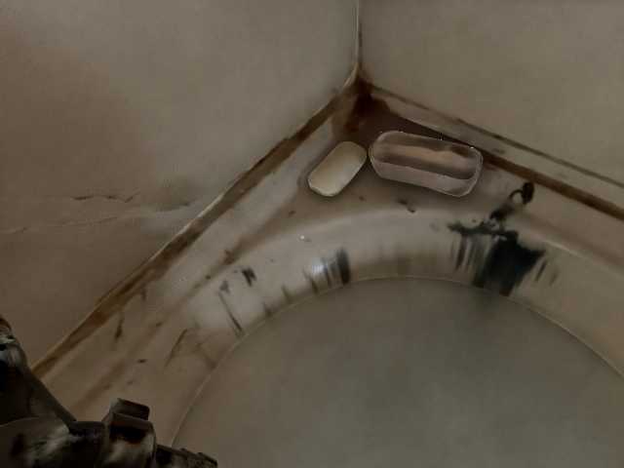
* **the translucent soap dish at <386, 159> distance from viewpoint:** 47 cm
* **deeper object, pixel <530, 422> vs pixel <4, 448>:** Pixel <530, 422>
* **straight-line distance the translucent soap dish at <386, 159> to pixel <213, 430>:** 29 cm
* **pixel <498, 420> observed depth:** 39 cm
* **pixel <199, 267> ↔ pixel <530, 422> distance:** 30 cm
